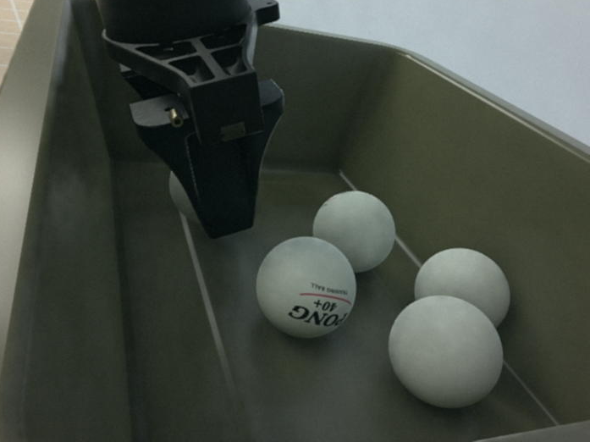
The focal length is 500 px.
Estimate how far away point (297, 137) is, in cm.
34.2
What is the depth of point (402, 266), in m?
0.272
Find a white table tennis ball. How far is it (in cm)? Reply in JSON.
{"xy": [317, 280], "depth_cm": 18.2}
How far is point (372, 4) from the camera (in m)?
0.594
